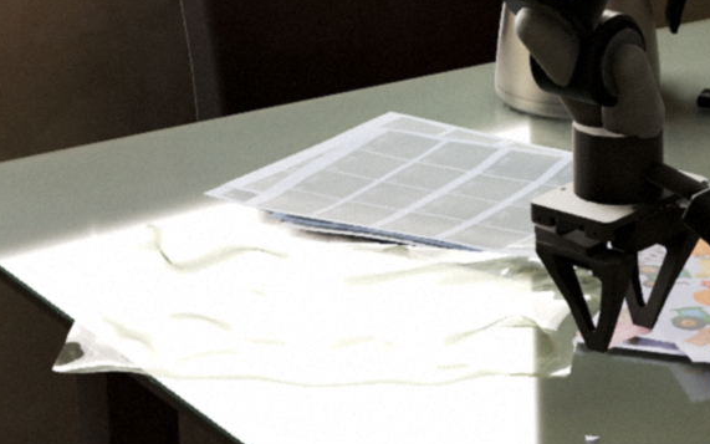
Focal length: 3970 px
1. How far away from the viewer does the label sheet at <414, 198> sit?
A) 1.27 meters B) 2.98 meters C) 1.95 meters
B
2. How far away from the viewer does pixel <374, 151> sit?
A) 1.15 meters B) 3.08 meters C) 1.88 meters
B
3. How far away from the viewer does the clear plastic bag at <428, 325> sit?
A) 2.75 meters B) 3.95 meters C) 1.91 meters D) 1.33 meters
A
